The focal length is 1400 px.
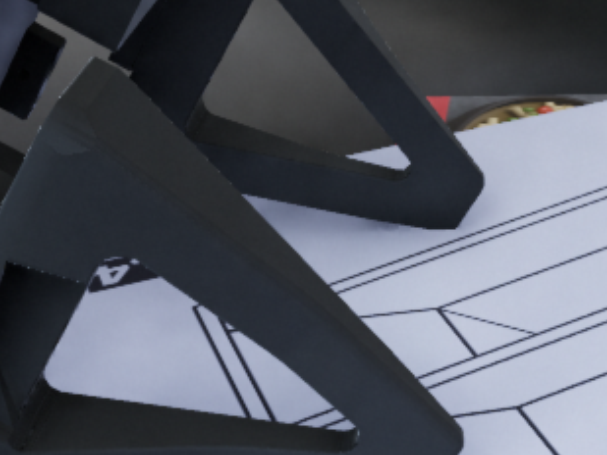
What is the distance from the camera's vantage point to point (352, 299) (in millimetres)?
270

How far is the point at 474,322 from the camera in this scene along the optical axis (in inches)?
10.16

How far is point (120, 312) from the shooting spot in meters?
0.274

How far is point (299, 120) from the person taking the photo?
1.210ft

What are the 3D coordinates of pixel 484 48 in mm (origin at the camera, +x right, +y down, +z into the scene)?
(53, -52, 405)

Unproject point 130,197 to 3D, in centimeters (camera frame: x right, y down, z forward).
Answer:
(-2.1, -0.4, 17.4)

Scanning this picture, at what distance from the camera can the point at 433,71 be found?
392 mm

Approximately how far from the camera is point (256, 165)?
293 mm

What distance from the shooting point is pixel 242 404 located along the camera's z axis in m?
0.242

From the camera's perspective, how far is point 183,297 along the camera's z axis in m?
0.277

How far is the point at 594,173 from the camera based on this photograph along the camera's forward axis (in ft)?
1.013

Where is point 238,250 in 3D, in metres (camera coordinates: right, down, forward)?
(-0.008, 0.003, 0.183)
